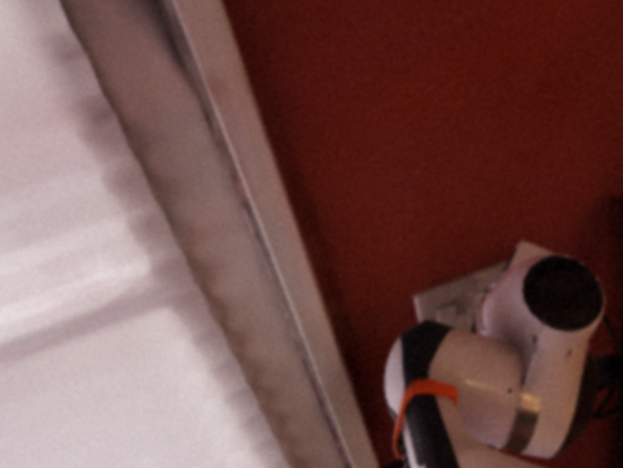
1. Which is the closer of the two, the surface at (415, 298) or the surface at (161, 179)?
The surface at (161, 179)
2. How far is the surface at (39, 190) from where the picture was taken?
63.2cm
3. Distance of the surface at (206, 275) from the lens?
74.1cm
